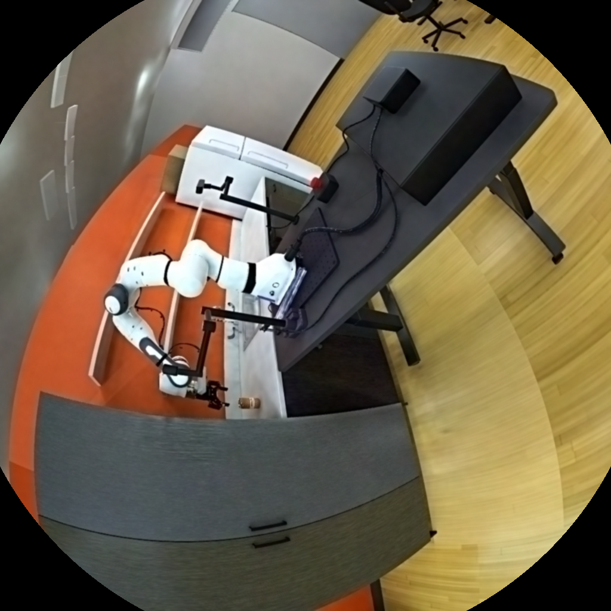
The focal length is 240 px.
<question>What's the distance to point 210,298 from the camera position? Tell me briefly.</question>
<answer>Measured from the camera, point 210,298 is 1769 mm away.</answer>
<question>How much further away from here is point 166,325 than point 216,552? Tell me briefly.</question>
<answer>The extra depth of point 166,325 over point 216,552 is 1016 mm.</answer>
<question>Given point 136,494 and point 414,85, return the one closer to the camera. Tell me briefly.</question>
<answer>Out of point 136,494 and point 414,85, closest to the camera is point 414,85.</answer>
